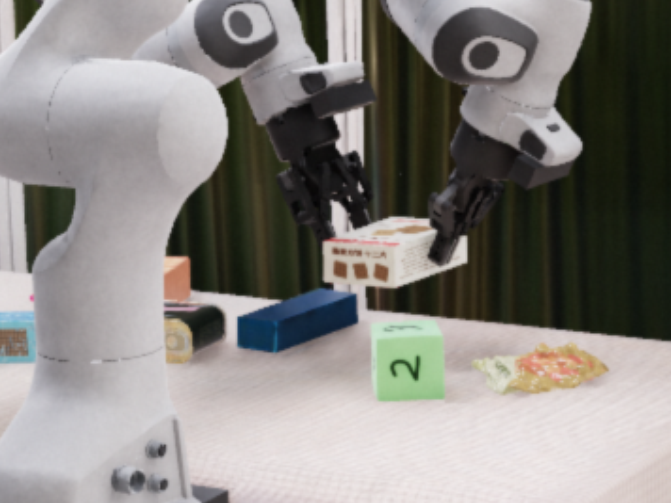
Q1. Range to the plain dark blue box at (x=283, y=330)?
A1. Somewhere near 2.55 m.

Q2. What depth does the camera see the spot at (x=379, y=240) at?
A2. Roughly 2.47 m.

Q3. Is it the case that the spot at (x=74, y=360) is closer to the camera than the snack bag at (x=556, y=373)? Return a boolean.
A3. true

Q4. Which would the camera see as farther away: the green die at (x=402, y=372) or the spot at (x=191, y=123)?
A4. I'd go with the green die at (x=402, y=372).

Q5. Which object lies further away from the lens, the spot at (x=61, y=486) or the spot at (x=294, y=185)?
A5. The spot at (x=294, y=185) sits farther back.

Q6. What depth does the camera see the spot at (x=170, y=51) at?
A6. I'd say 2.47 m.

